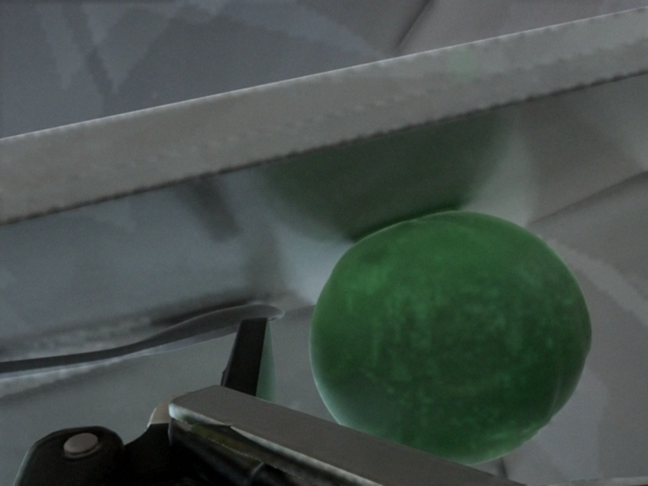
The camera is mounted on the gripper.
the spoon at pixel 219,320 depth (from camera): 21.3 centimeters.
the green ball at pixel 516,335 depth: 13.3 centimeters.
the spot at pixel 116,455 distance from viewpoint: 10.4 centimeters.
